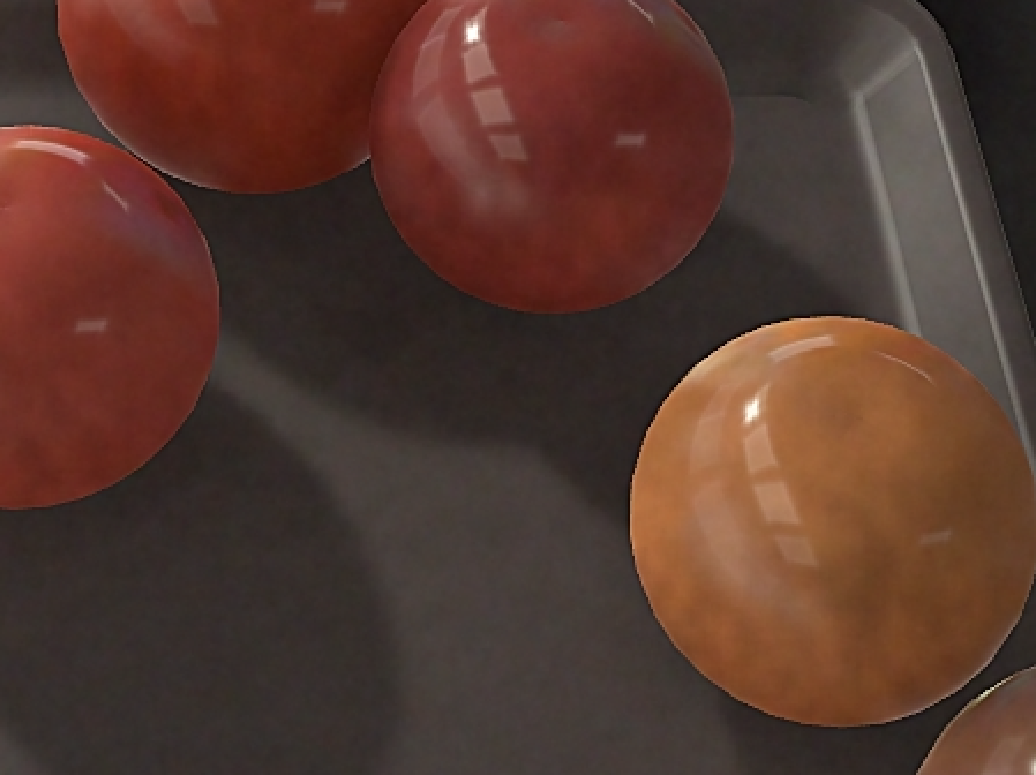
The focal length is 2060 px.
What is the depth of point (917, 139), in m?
0.27
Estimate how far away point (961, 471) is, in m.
0.20
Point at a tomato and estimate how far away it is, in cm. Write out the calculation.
Position in the image: (552, 111)
Endpoints: (369, 133), (733, 133)
Size in the image = 733 − 369 = 364 px
True size ≈ 4.2 cm
Depth = focal length × true size ÷ size in the image = 2060 × 4.2 ÷ 364 = 23.8 cm
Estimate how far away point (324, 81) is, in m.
0.24
